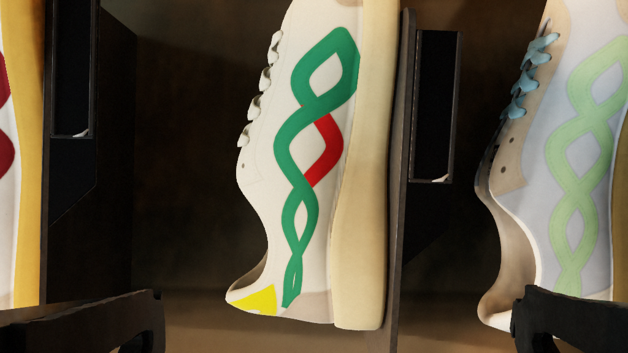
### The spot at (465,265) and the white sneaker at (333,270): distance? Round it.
The real-world distance between the spot at (465,265) and the white sneaker at (333,270) is approximately 16 centimeters.

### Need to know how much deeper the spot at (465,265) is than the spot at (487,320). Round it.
Behind the spot at (487,320), at a greater camera distance, sits the spot at (465,265), by 8 centimeters.

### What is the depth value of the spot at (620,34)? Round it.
The camera is separated from the spot at (620,34) by 29 centimeters.

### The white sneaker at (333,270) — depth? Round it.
From the lens, the white sneaker at (333,270) is about 30 centimeters away.

